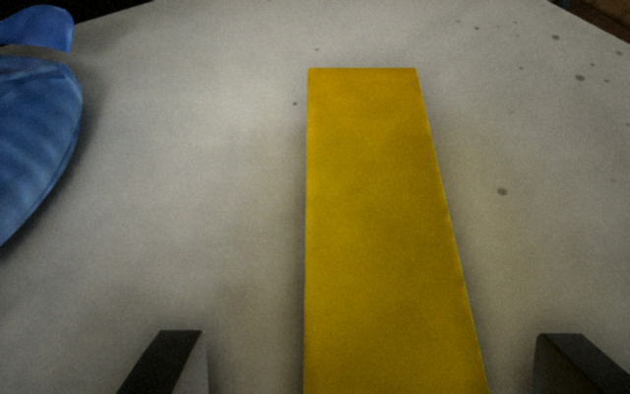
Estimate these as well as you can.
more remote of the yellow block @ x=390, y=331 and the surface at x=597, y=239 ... the surface at x=597, y=239
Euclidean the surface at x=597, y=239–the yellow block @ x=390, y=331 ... 2.5 in
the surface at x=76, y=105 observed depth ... 4.9 in
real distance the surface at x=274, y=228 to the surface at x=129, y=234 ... 1.3 in
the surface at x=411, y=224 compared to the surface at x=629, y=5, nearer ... the surface at x=411, y=224
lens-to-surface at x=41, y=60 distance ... 5.5 in
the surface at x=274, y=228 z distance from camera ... 4.4 in
